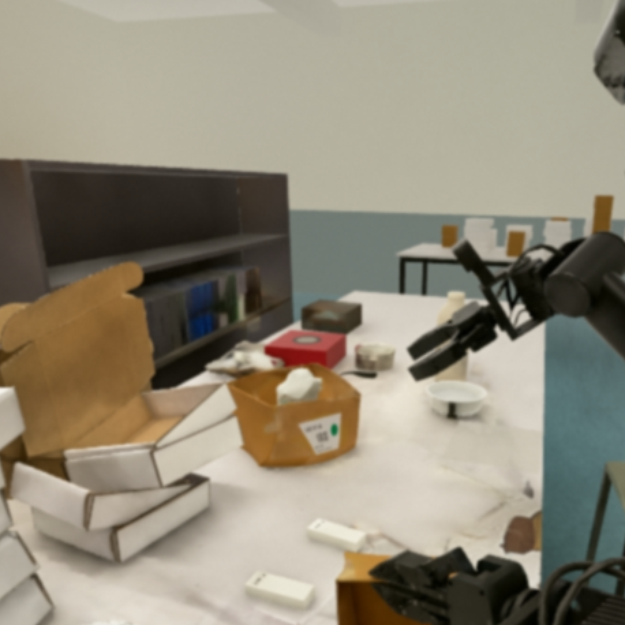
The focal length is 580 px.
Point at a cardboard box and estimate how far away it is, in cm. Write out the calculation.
Position in the image: (81, 322)
Edge pixels: (71, 283), (140, 450)
Size in pixels = sqrt((140 - 71)**2 + (450 - 283)**2) = 181 px
Physical size ~ 27.6 cm
Depth = focal length * physical size / size in pixels = 580 * 27.6 / 181 = 88.4 cm
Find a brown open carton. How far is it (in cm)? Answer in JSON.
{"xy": [281, 430], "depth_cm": 116.4}
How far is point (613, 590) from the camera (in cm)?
219.8
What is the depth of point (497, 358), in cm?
202.8
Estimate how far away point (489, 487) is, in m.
1.156
